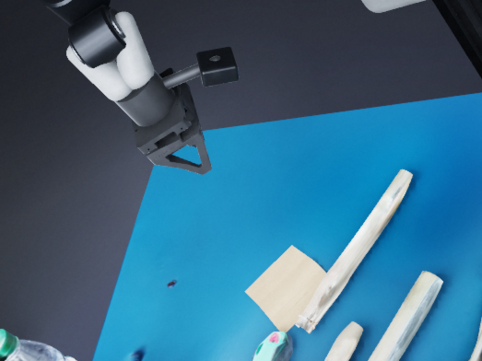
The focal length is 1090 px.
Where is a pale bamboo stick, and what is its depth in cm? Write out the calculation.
Position in the image: (356, 253)
Opposite edges: (303, 328), (408, 172)
Span in the image = sqrt((408 - 303)^2 + (328 - 172)^2) = 188 px
True span: about 22.3 cm
Depth = focal length * true span / span in the image = 1090 * 22.3 / 188 = 129.3 cm
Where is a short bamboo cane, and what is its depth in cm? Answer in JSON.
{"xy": [344, 354], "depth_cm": 117.4}
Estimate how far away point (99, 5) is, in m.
1.210
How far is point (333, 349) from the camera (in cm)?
117.9
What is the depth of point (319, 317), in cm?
123.9
